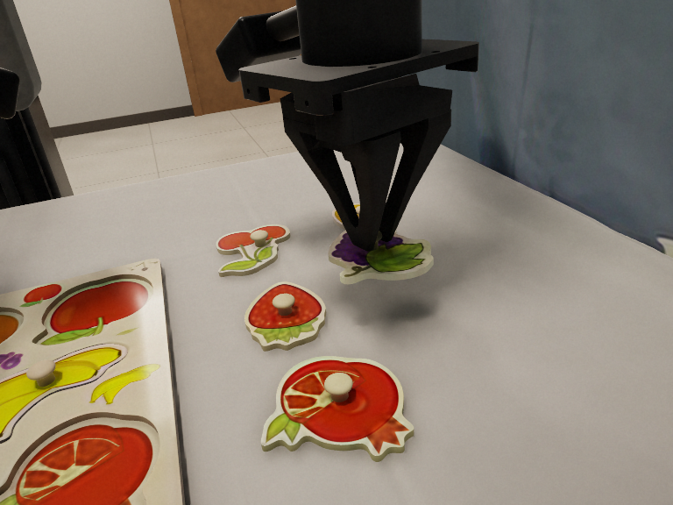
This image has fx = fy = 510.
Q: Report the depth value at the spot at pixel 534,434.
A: 21.5 cm
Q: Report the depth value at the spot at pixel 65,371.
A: 26.3 cm
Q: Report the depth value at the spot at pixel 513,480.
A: 19.7 cm
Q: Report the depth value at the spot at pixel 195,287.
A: 33.9 cm
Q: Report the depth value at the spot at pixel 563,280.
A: 31.1 cm
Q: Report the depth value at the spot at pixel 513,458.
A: 20.5 cm
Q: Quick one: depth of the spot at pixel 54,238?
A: 42.2 cm
